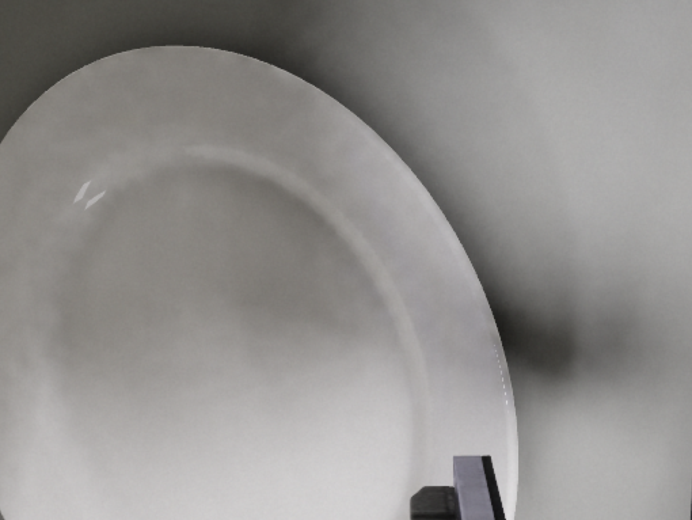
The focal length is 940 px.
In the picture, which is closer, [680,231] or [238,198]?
[680,231]

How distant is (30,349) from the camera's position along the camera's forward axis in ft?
0.970

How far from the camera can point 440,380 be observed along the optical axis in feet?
0.717

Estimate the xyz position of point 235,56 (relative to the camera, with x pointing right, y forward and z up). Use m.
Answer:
(-0.027, 0.225, 0.049)

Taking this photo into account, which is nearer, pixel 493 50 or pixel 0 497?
pixel 493 50

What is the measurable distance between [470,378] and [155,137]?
0.107 metres

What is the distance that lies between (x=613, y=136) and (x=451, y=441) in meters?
0.079

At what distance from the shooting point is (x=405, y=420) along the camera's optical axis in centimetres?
23.6

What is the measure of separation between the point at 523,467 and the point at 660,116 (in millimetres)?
90

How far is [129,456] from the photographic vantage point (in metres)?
0.292

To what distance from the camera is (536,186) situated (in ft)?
0.702

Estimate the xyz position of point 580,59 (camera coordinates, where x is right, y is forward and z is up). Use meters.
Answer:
(0.051, 0.203, 0.044)

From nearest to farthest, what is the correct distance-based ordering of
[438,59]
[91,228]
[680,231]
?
[680,231], [438,59], [91,228]

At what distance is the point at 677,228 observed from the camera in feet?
0.655

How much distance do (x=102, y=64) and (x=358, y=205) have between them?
8.2 centimetres

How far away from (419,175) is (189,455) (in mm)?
113

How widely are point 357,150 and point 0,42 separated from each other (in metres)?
0.144

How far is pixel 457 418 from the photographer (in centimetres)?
21.6

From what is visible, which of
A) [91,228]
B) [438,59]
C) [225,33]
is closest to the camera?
[438,59]

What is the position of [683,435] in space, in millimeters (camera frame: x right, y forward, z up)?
(75, 207, -39)

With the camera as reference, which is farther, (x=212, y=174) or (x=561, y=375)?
(x=212, y=174)

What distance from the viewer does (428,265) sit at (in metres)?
0.211

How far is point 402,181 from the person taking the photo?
0.683 feet
